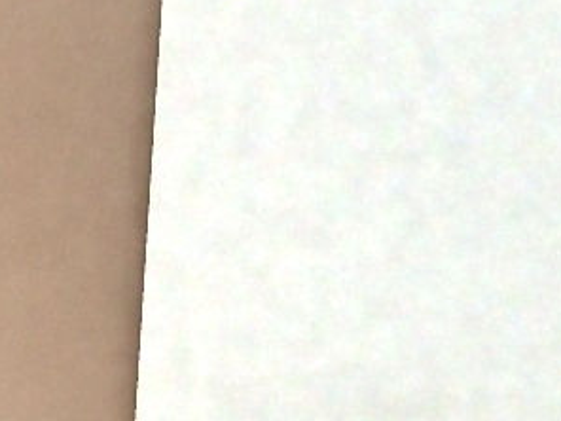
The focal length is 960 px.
The distance between the lens and the point at 65,327 is 30.8 cm.
The scene depth at the point at 146,196 is 30.9 cm.
The point at 326,317 and the point at 146,196 sit about 7.2 cm from each other.
Seen from the camera, the point at 296,308 lies at a depth of 28.4 cm.
Between the point at 296,308 and the point at 287,291, the distance is 0.6 cm.
Going straight from the point at 205,133 to the point at 302,44 covers 4.0 cm.
Along the camera's viewing axis, the point at 205,133 is 30.0 cm out.
The point at 326,317 has a depth from the camera of 28.2 cm.
